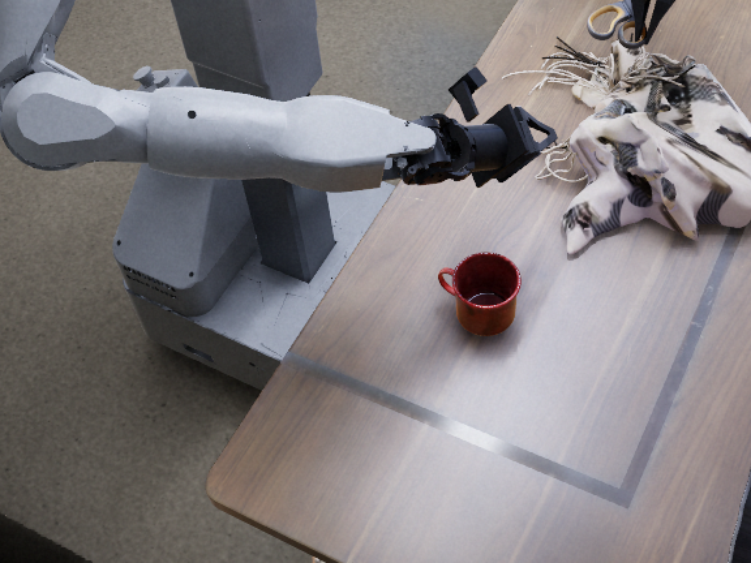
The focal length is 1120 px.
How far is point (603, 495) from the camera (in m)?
1.377
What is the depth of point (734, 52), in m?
1.781
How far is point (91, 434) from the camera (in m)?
2.467
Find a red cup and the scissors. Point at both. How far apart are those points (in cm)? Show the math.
Red cup: at (493, 280), depth ≈ 153.9 cm
Scissors: at (626, 8), depth ≈ 159.2 cm
Difference in the image plane ≈ 43.2 cm
Depth difference = 159.2 - 153.9 = 5.3 cm
Straight-line distance = √(difference in the image plane² + depth difference²) = √(43.2² + 5.3²) = 43.5 cm
